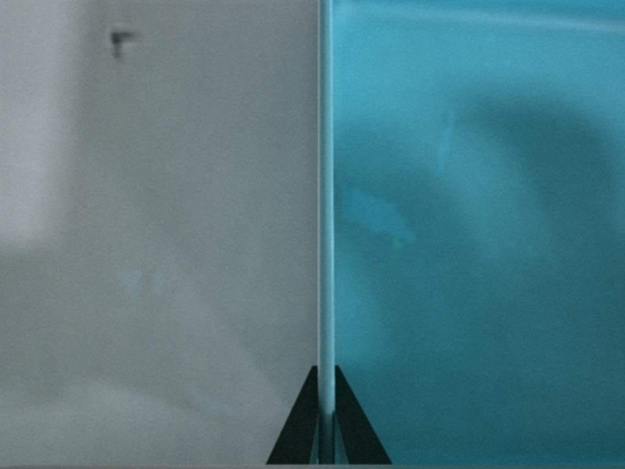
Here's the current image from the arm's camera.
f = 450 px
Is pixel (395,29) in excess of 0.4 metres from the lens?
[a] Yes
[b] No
[b]
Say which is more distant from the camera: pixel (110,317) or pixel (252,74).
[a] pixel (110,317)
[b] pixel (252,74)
[b]
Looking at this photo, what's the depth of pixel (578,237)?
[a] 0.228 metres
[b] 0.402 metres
[a]
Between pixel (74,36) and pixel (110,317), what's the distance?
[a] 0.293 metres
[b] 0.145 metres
[b]
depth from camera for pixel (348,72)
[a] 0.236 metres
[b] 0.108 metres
[a]
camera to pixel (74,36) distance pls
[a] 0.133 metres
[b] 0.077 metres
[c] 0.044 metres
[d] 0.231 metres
[d]
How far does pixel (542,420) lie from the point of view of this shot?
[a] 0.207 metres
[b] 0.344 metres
[a]
